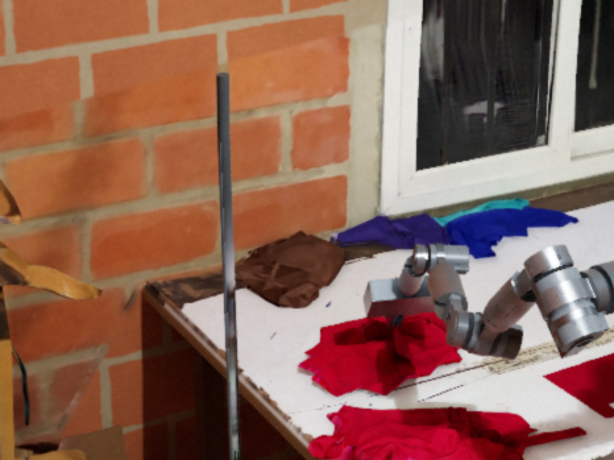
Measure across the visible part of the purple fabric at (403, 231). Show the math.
True span ≈ 25.2 cm
Edge pixels: (337, 238), (445, 228)
Span in the image = √((445 − 337)² + (238 − 228)²) = 108 px
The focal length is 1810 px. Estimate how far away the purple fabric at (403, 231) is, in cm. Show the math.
Distance = focal length × true span ÷ span in the image = 1810 × 25.2 ÷ 108 = 422.3 cm
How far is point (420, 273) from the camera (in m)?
3.34
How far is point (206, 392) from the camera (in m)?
3.96
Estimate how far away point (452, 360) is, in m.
3.58
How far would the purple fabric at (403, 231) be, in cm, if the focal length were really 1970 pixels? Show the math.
Distance = focal length × true span ÷ span in the image = 1970 × 25.2 ÷ 108 = 459.7 cm
